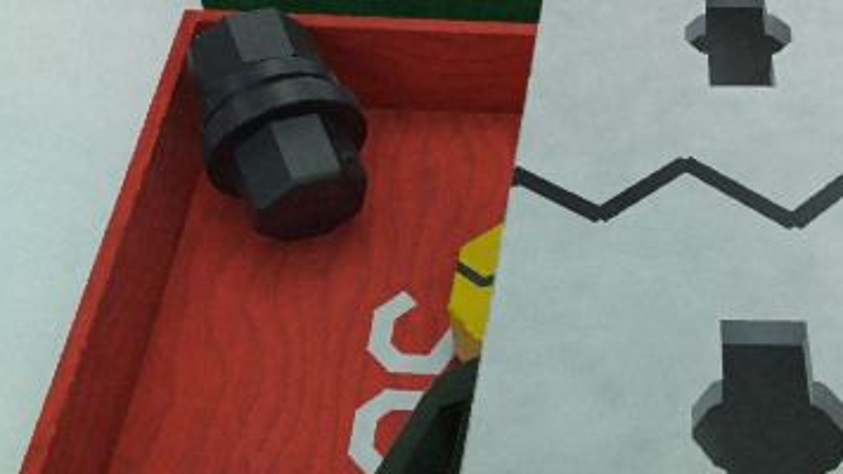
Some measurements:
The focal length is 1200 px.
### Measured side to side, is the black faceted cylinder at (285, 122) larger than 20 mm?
yes

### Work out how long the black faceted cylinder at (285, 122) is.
around 53 mm

